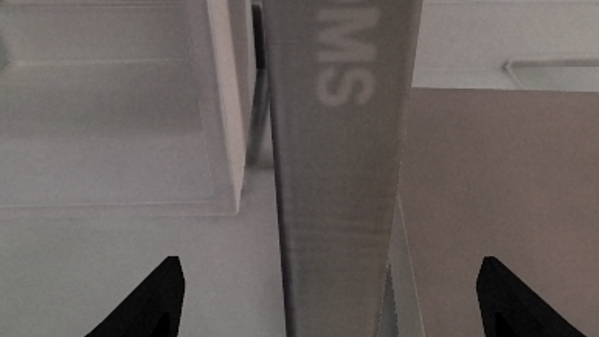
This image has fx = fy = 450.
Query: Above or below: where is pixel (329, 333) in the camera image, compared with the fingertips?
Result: below
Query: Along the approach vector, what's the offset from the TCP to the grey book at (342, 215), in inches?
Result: ~0.8 inches
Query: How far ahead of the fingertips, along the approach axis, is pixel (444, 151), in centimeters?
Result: ~13.0 centimeters
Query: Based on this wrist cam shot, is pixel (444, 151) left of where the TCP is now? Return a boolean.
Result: false
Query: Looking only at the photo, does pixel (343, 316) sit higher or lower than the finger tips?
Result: lower
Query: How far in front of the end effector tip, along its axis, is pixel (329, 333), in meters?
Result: ~0.022 meters
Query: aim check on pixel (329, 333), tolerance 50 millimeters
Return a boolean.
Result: false
